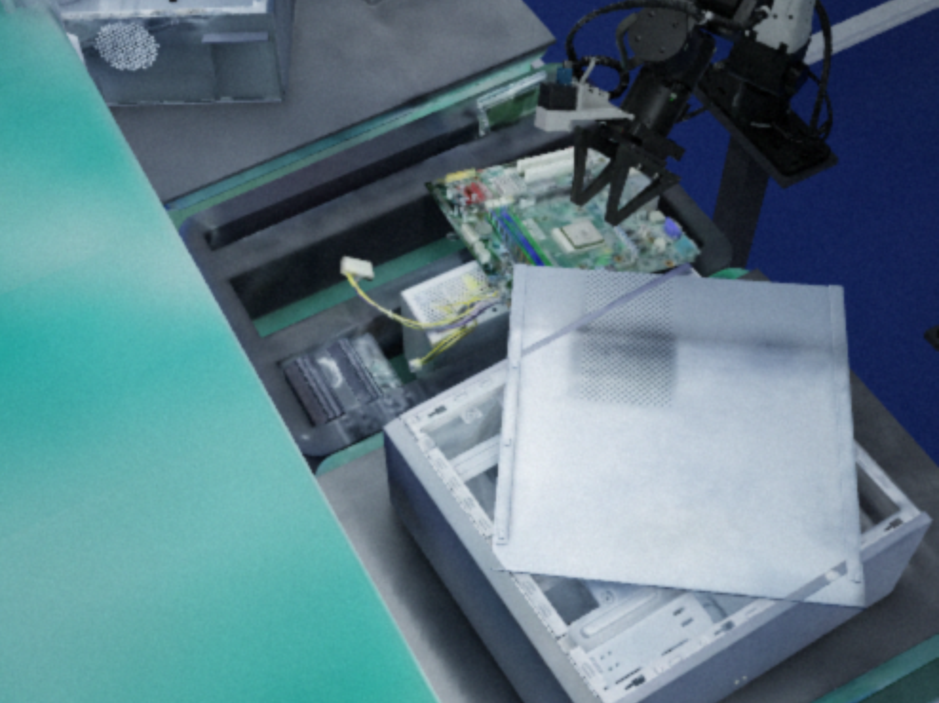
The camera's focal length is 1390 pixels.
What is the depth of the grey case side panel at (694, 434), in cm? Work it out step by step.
Actual span: about 33.0 cm
Edge pixels: (502, 420), (853, 447)
Span in pixels = sqrt((853 - 502)^2 + (447 - 420)^2) = 352 px
Depth = focal length * actual span / span in pixels = 1390 * 33.0 / 352 = 130.3 cm
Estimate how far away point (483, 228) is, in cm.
166.2
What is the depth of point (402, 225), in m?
1.79
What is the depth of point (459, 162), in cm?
179.1
